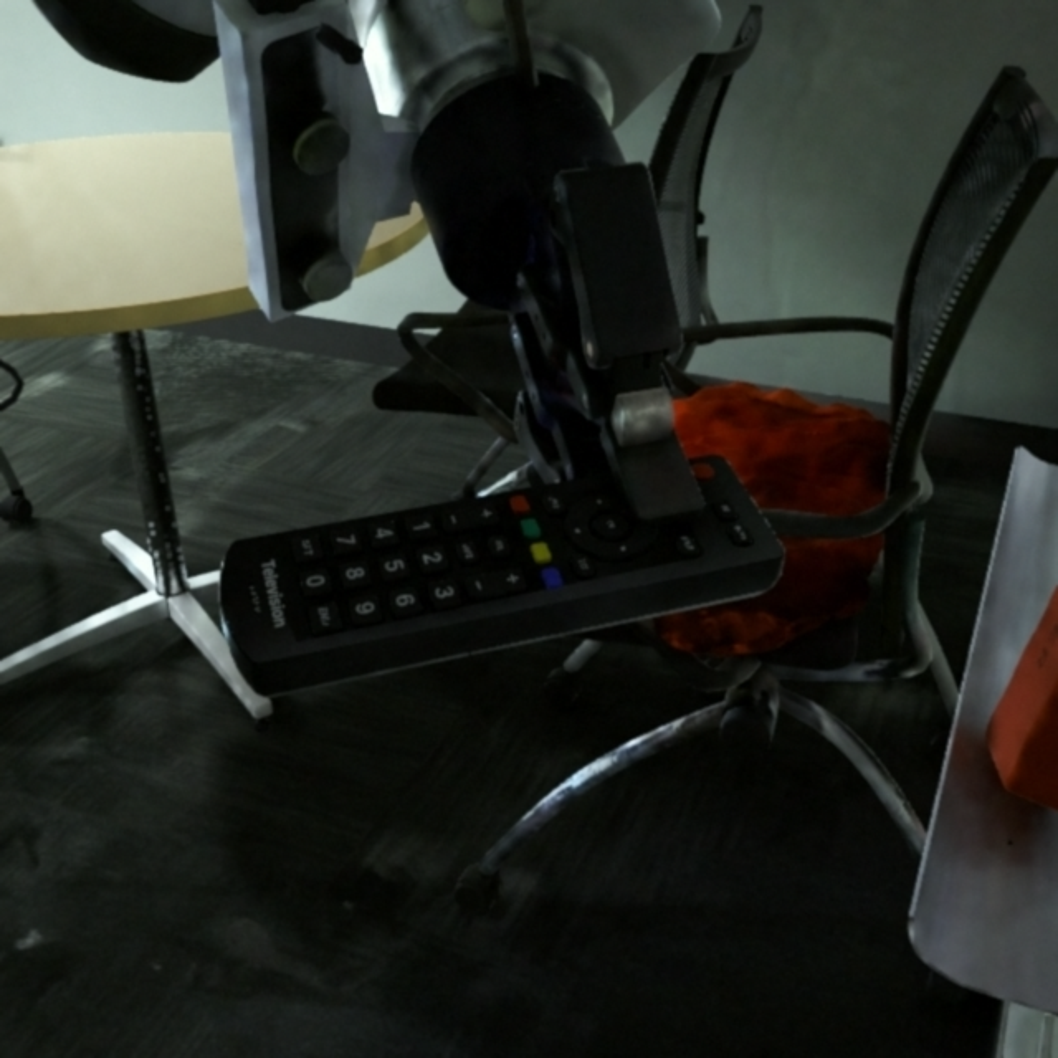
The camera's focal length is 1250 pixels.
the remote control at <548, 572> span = 16 cm
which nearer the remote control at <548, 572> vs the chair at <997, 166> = the remote control
